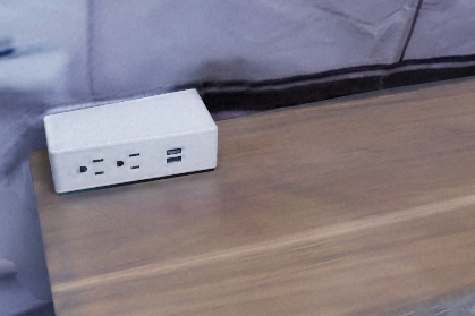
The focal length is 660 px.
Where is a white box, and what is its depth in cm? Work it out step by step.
Position in the image: (152, 130)
Edge pixels: (48, 155), (217, 127)
Size in the image = √((217 − 48)² + (155 − 127)²) = 171 px
Physical size ≈ 13.9 cm
Distance = focal length × physical size ÷ size in the image = 660 × 13.9 ÷ 171 = 53.6 cm
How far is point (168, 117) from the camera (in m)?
0.570
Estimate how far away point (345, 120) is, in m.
0.661
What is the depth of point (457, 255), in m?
0.515
